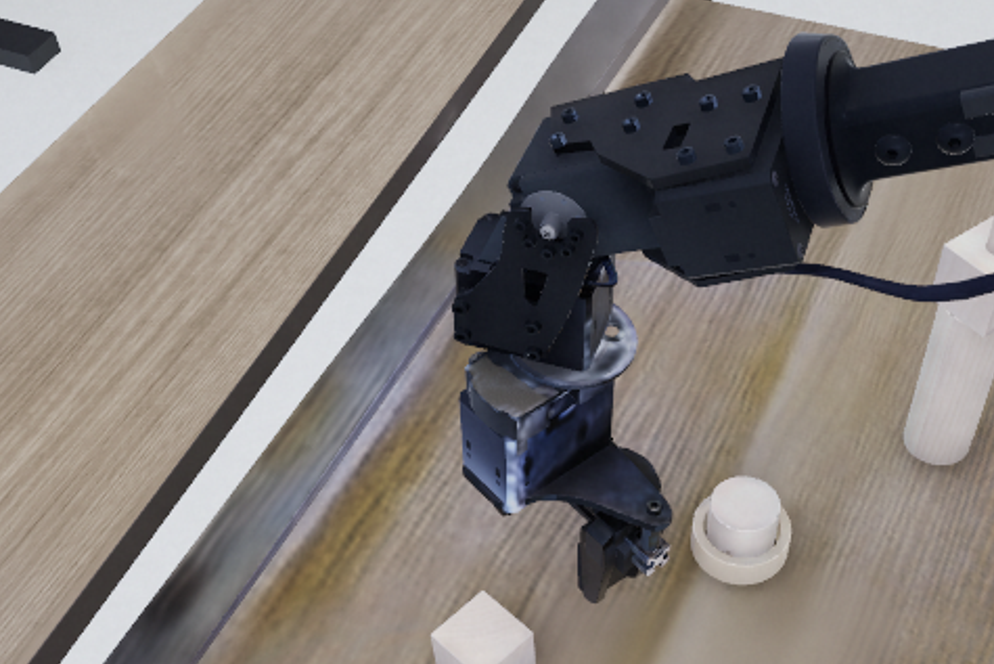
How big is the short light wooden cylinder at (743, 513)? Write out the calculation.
Actual span ≈ 3.4 cm
Endpoints: (738, 556), (748, 477)
Span in pixels = sqrt((748 - 738)^2 + (556 - 477)^2) = 80 px
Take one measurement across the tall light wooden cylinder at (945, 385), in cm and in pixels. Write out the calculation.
Actual span ≈ 2.9 cm
Endpoints: (918, 378), (987, 396)
Span in pixels = sqrt((987 - 918)^2 + (396 - 378)^2) = 71 px
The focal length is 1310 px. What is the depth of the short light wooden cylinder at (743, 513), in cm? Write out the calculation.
Depth = focal length * actual span / span in pixels = 1310 * 3.4 / 80 = 55.7 cm
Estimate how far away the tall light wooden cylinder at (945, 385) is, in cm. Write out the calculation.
Depth = focal length * actual span / span in pixels = 1310 * 2.9 / 71 = 53.5 cm
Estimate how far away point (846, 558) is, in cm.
56.8
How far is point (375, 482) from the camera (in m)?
0.613
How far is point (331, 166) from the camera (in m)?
0.548
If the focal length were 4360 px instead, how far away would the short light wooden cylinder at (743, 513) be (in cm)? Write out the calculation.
Depth = focal length * actual span / span in pixels = 4360 * 3.4 / 80 = 185.3 cm
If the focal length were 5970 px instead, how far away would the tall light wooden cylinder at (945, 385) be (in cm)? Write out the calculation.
Depth = focal length * actual span / span in pixels = 5970 * 2.9 / 71 = 243.8 cm
